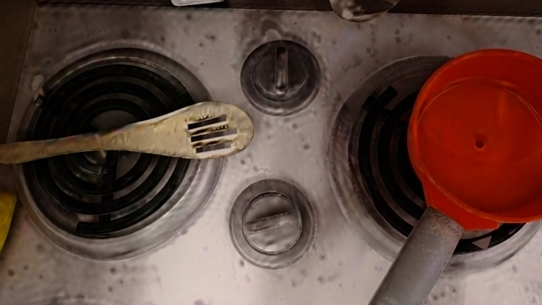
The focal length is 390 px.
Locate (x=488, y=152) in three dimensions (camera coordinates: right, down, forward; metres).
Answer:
(0.123, 0.000, 0.221)

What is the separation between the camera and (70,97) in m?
0.26

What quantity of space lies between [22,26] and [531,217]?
0.33 m

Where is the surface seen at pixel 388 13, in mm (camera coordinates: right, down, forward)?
(80, -95, 267)

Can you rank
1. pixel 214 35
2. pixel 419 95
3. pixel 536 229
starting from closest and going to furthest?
1. pixel 419 95
2. pixel 536 229
3. pixel 214 35

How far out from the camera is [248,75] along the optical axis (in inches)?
10.04

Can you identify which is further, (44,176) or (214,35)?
(214,35)

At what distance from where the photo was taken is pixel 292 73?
249 millimetres

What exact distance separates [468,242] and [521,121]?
76mm

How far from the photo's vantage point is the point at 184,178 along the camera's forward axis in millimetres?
242

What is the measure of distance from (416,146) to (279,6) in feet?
0.45

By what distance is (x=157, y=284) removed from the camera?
0.23 m

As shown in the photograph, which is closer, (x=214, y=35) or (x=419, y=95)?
(x=419, y=95)

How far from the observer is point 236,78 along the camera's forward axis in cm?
26.1

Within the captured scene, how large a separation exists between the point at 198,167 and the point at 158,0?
123mm

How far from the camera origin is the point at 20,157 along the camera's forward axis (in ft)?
0.76

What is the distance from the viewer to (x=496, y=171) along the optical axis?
0.22 m
